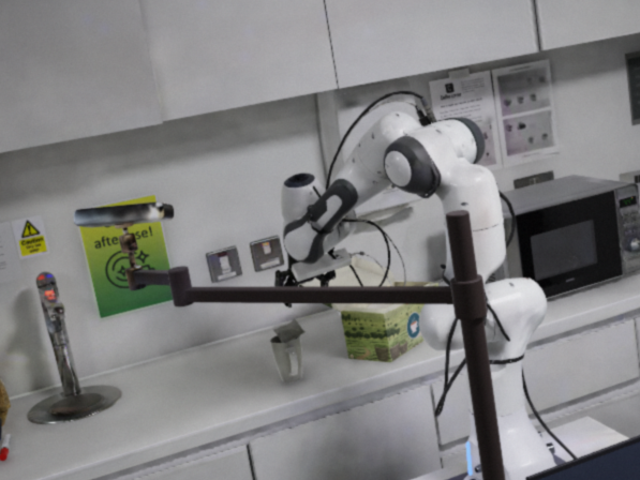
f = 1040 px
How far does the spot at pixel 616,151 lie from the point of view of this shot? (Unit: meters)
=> 3.23 m, roughly.
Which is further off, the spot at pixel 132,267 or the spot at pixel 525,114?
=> The spot at pixel 525,114 is farther.
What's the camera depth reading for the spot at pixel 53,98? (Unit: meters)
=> Around 2.31 m.
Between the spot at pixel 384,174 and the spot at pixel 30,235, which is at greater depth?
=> That would be the spot at pixel 30,235.
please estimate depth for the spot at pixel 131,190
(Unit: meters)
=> Roughly 2.71 m.
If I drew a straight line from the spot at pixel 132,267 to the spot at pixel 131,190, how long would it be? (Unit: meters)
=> Around 0.90 m.
